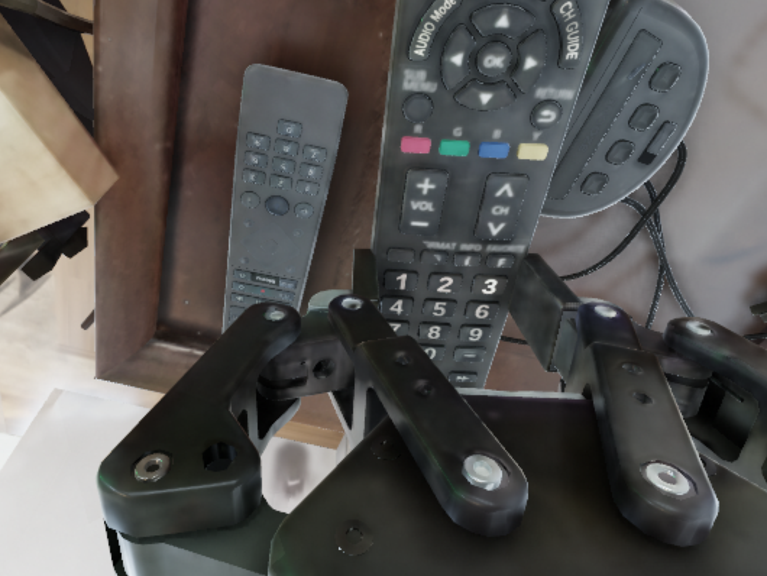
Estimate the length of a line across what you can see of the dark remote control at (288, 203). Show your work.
Actual size ≈ 4.6 cm
Opposite edges: (231, 197), (323, 207)
Apparent size = sqrt((323 - 231)^2 + (207 - 197)^2) = 93 px
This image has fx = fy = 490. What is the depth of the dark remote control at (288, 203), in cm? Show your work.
Distance = focal length * actual size / apparent size = 490 * 4.6 / 93 = 24.2 cm
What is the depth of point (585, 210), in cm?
21.5
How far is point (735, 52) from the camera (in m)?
0.213
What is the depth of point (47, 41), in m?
0.223
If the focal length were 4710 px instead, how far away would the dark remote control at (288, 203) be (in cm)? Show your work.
Distance = focal length * actual size / apparent size = 4710 * 4.6 / 93 = 233.0 cm
